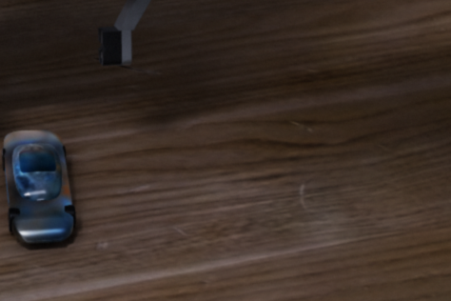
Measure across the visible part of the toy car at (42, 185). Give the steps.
True size ≈ 3.0 cm
Endpoints: (6, 189), (69, 183)
Apparent size = sqrt((69 - 6)^2 + (189 - 183)^2) = 63 px
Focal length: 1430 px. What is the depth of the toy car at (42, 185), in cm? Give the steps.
Depth = focal length * true size / apparent size = 1430 * 3.0 / 63 = 68.1 cm
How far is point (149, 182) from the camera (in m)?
0.719
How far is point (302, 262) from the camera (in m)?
0.679
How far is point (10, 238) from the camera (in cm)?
67.6
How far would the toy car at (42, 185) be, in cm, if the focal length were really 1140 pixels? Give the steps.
Depth = focal length * true size / apparent size = 1140 * 3.0 / 63 = 54.3 cm
